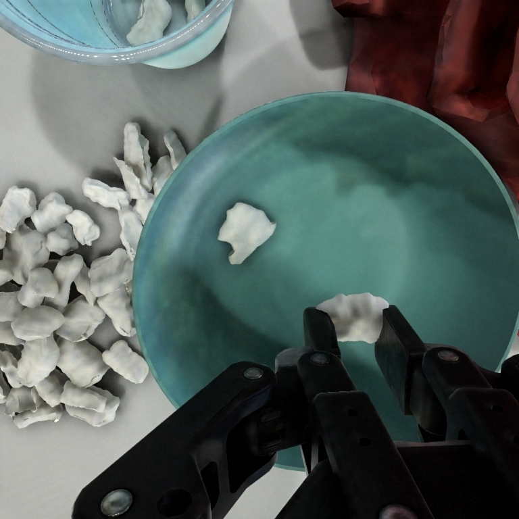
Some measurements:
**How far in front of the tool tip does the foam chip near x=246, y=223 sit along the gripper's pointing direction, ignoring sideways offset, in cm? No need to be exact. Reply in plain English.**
The axial distance from the jaws to the foam chip near x=246, y=223 is 9 centimeters.

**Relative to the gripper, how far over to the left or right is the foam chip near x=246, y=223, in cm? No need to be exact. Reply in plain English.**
Compared with the fingertips, the foam chip near x=246, y=223 sits off to the side by 4 centimeters to the left.

